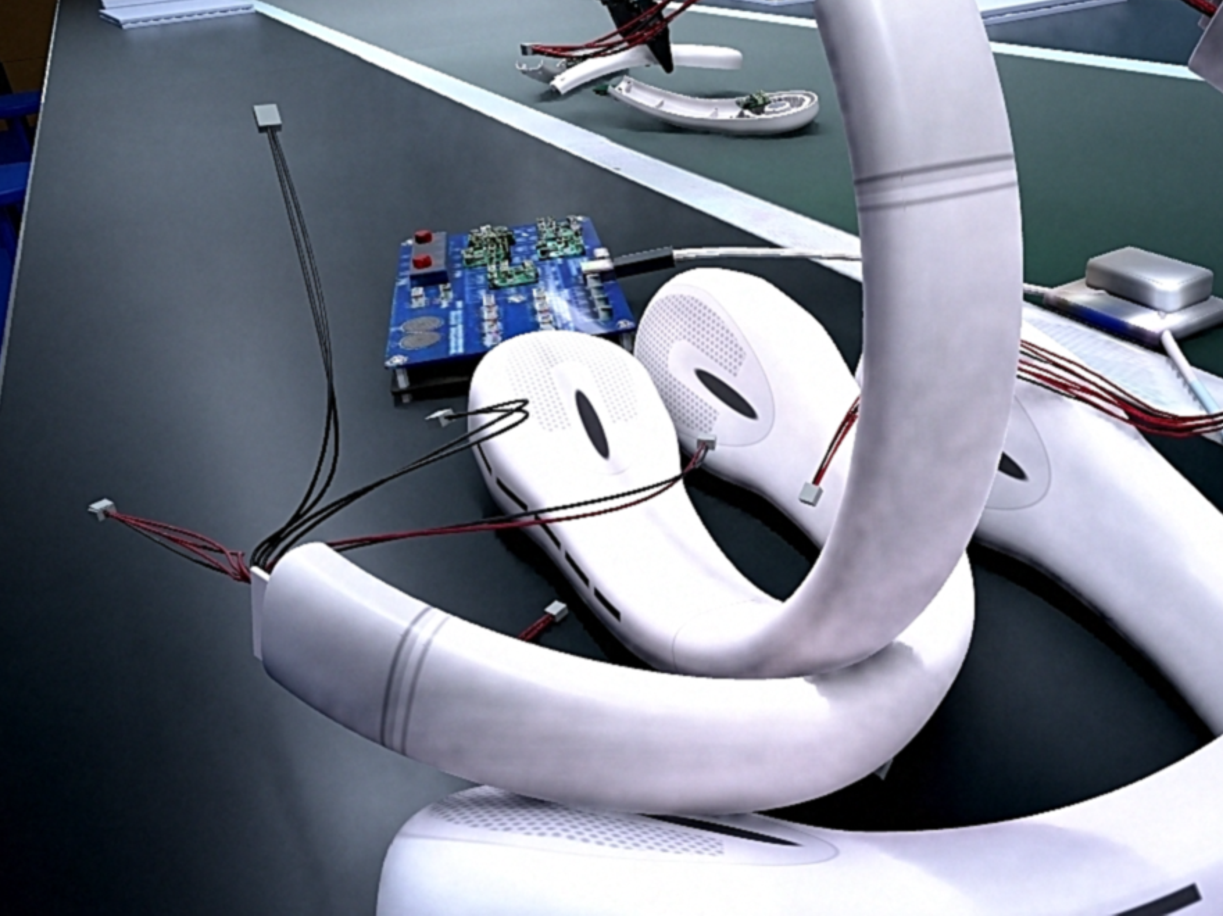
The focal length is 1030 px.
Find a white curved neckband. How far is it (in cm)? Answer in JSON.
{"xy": [957, 299], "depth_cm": 13.7}
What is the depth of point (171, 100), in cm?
114.5
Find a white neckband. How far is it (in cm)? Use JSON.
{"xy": [417, 680], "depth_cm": 15.9}
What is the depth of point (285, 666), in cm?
17.0
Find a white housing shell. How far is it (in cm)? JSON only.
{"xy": [782, 113], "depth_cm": 77.2}
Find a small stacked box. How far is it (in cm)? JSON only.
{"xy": [1126, 315], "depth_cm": 41.8}
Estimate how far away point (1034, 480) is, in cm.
27.2
